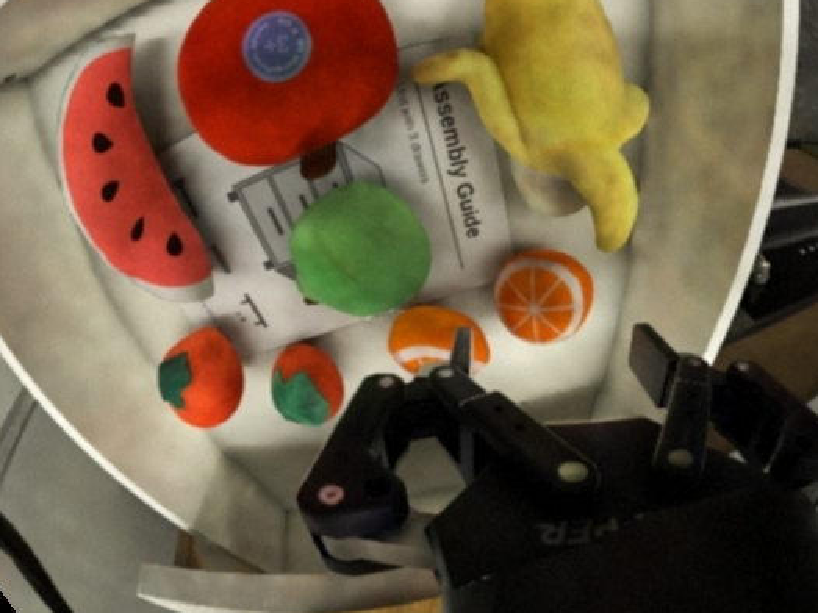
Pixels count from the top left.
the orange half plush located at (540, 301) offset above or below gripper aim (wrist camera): up 0.6 cm
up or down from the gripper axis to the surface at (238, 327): down
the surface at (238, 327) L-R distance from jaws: left 18.8 cm
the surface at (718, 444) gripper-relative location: right 16.7 cm, down 12.5 cm and forward 4.9 cm
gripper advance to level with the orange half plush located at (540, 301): 3.4 cm
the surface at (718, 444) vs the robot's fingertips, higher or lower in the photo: lower
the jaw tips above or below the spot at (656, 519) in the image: above
